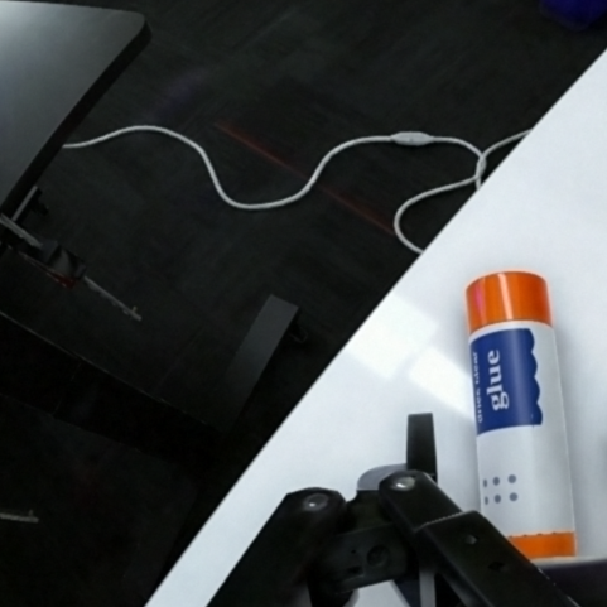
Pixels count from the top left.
Estimate how far from the lens the glue stick @ 529,494 is.
A. 14.3 cm B. 4.1 cm C. 7.6 cm D. 26.8 cm
=> A
How far away from the viewer does pixel 519,234 sit?
A. 8.4 cm B. 13.0 cm C. 20.3 cm D. 31.7 cm
=> C
Tell me the distance from the viewpoint to pixel 255,203.
A. 131.3 cm B. 282.8 cm
=> A
Which is closer to the camera if you compare pixel 367,303 and pixel 361,425?
A. pixel 361,425 B. pixel 367,303
=> A
Is the camera more than 60 cm away from pixel 202,143?
A. Yes B. No
=> A
Find the depth of pixel 133,419.
A. 130.4 cm B. 76.7 cm C. 221.7 cm
=> B
the camera and pixel 81,136 more than 96 cm apart?
A. No B. Yes
=> B
